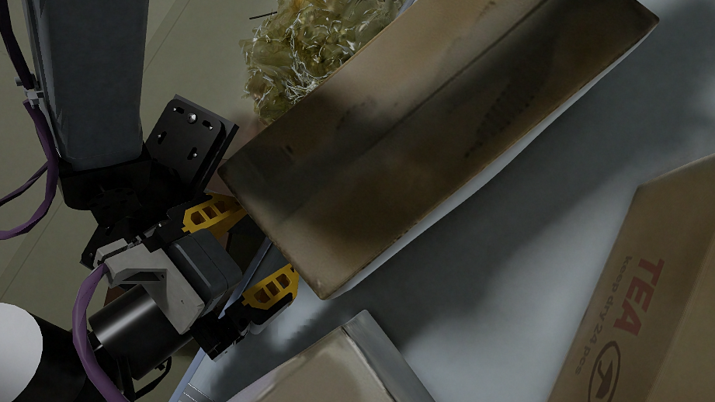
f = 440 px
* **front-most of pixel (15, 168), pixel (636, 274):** pixel (636, 274)
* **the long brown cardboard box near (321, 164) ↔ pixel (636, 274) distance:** 9.7 in
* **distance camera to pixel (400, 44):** 13.0 in
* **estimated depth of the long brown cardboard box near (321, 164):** 12.8 in
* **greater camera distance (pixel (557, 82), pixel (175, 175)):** pixel (175, 175)
